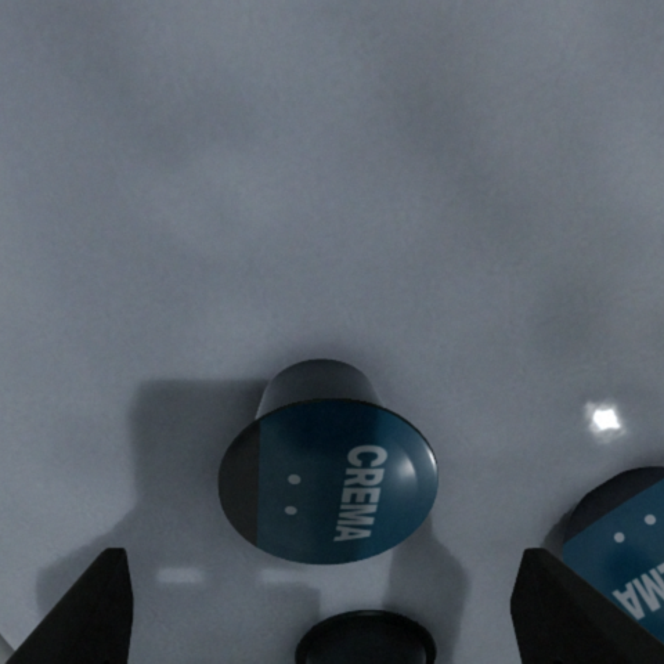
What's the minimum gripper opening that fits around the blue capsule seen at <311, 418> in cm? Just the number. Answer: 3.6
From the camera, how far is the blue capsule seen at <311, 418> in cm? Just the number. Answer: 10.5
